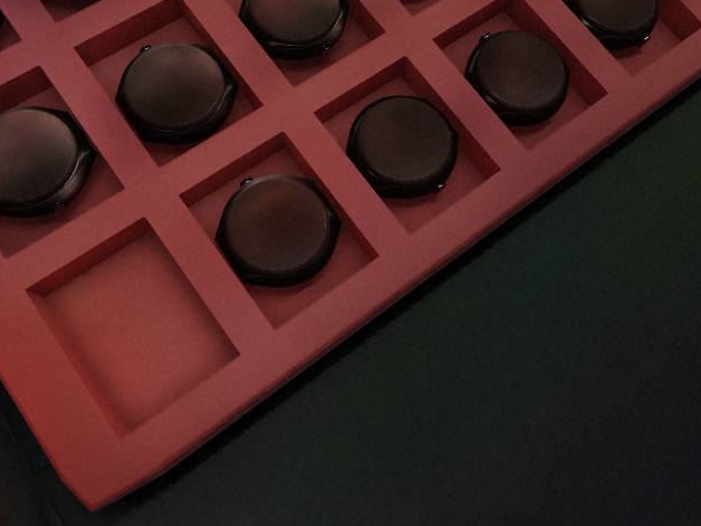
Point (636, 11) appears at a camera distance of 26 cm.
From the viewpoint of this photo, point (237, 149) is 23 cm away.
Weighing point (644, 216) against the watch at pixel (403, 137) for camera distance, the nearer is the watch at pixel (403, 137).
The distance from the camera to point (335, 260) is 23 cm.
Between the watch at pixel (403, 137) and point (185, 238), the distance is 10 cm.
